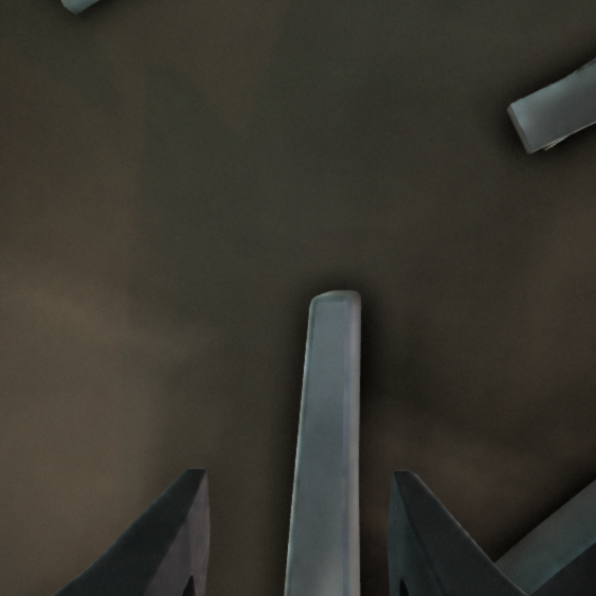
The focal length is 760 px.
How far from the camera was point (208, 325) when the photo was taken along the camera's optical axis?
154 millimetres

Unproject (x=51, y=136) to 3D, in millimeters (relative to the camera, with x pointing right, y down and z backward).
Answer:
(-51, -33, -156)

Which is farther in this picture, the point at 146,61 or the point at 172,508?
the point at 146,61

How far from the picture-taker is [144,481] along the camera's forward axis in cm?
15.8

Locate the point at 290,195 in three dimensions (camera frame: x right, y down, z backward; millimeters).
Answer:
(-1, -20, -150)

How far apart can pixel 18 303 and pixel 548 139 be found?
110 millimetres

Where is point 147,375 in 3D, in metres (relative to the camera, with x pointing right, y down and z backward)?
(-0.031, 0.016, -0.156)

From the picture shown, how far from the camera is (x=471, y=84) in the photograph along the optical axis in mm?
143

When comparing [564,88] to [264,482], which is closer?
[564,88]

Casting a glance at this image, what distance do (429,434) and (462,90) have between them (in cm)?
6.7

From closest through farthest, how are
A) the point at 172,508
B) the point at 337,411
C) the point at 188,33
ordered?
the point at 172,508, the point at 337,411, the point at 188,33

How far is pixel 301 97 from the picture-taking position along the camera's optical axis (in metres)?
0.148

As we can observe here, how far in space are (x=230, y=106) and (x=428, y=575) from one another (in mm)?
100

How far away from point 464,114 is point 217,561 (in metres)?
0.101

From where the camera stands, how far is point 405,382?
0.486ft

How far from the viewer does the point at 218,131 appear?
15.1 centimetres

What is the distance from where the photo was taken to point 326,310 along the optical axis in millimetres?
128

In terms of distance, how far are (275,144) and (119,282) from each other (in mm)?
43

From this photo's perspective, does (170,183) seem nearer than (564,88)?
No

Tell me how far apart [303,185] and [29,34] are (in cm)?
6.5

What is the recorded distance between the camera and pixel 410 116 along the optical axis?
5.71 inches

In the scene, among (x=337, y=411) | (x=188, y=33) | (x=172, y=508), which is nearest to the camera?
(x=172, y=508)

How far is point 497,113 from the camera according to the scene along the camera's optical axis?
143 millimetres
